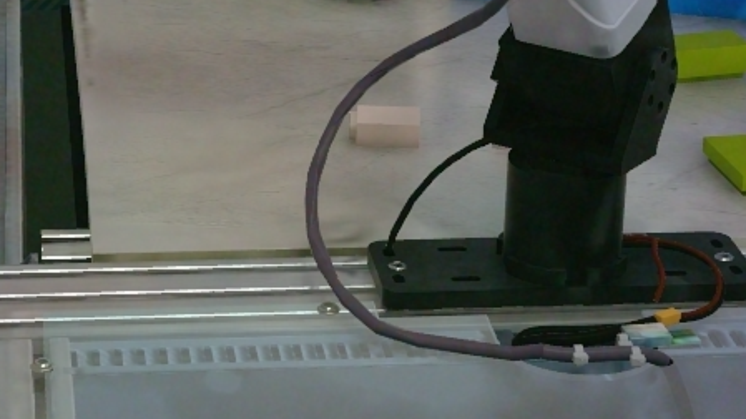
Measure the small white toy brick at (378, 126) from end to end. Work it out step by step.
Real span ~ 4.3 cm
Opposite edges: (349, 126), (419, 126)
Apparent span = 419 - 349 = 70 px
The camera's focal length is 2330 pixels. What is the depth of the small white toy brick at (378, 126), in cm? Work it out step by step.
Depth = focal length * real span / apparent span = 2330 * 4.3 / 70 = 143.1 cm
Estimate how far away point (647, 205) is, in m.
1.347
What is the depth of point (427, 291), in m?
1.200
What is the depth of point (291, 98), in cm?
150.5
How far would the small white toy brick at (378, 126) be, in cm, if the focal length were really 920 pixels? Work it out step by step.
Depth = focal length * real span / apparent span = 920 * 4.3 / 70 = 56.5 cm
